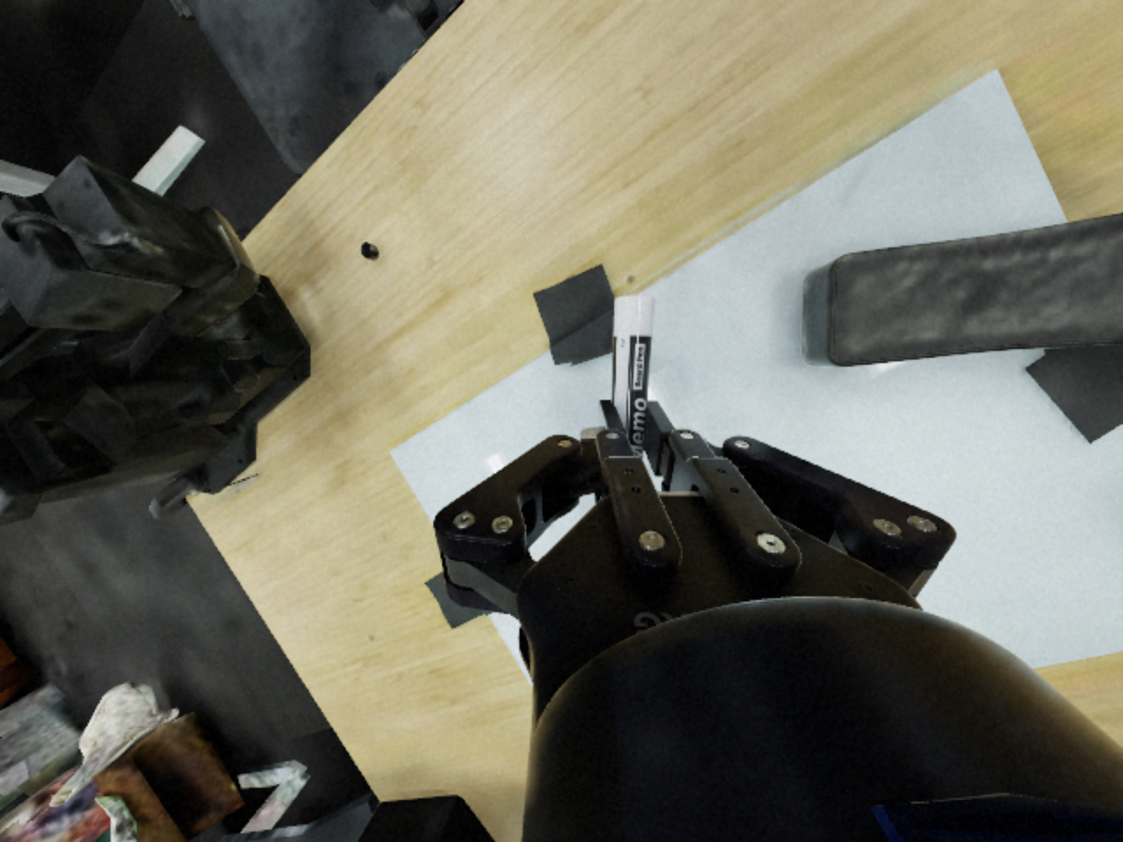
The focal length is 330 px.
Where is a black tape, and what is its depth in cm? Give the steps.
Pixel: (565, 318)
Edges: (567, 279), (594, 359)
Size in pixels = sqrt((594 - 567)^2 + (359 - 279)^2) = 84 px
Real size ≈ 5.3 cm
Distance = focal length * real size / size in pixels = 330 * 5.3 / 84 = 20.8 cm
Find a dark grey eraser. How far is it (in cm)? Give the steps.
Pixel: (1085, 304)
Edges: (958, 238), (968, 354)
Size in pixels = sqrt((968 - 958)^2 + (354 - 238)^2) = 116 px
Real size ≈ 4.9 cm
Distance = focal length * real size / size in pixels = 330 * 4.9 / 116 = 13.9 cm
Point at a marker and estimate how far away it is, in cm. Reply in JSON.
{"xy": [632, 402], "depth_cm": 15.4}
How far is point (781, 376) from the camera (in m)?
0.192
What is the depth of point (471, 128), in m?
0.209
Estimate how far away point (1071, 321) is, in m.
0.137
